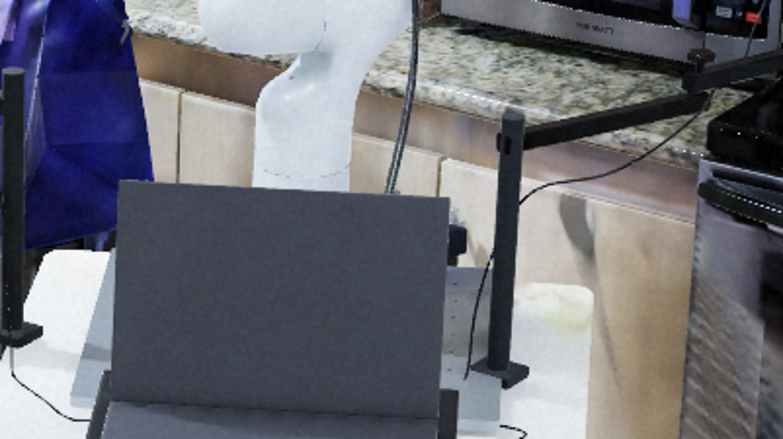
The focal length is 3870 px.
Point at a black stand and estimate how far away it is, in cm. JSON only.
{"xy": [315, 352], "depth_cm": 397.3}
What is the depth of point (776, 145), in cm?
461.6
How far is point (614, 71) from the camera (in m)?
5.01
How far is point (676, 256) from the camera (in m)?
4.86
